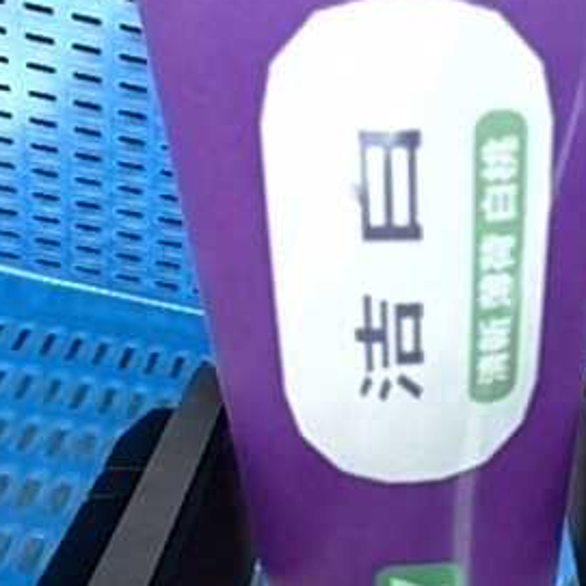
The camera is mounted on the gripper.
Which has more distance from the camera: the purple toothpaste tube located at column 360, row 50 or the spot at pixel column 558, row 541? Reply in plain English.
Answer:
The more distant is the spot at pixel column 558, row 541.
Let me know the depth of the spot at pixel column 414, row 310. Measure in millimetres. Reply in plain English.
Answer:
It's roughly 64 mm from the lens.
Need depth of the spot at pixel column 98, row 50 from the camera. Measure in millimetres. Reply in plain English.
Answer:
Roughly 228 mm from the viewpoint.
What is the distance between the camera and the spot at pixel column 3, row 273? Measure in millimetres. Reply in plain English.
Answer:
264 mm or so.
Which is the more distant of the spot at pixel column 7, row 342 and the spot at pixel column 243, row 297? Reply in plain English.
Answer:
The spot at pixel column 7, row 342 is farther.
Work out how far the spot at pixel column 124, row 128 is from the camera's viewpoint. Measure in millimetres. Reply in plain English.
Answer:
The camera is 234 mm from the spot at pixel column 124, row 128.
